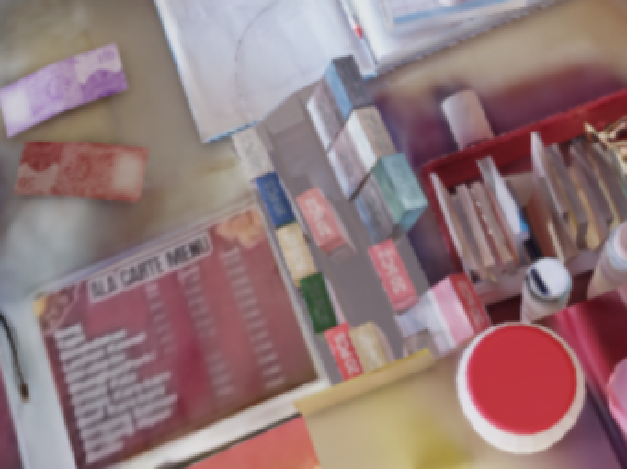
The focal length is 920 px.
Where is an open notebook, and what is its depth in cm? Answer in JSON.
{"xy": [304, 37], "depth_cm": 104.2}
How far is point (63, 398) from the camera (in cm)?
97.5
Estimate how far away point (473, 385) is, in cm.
54.5
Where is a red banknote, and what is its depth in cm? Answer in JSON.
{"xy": [116, 175], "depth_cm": 104.4}
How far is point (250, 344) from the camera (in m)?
0.95
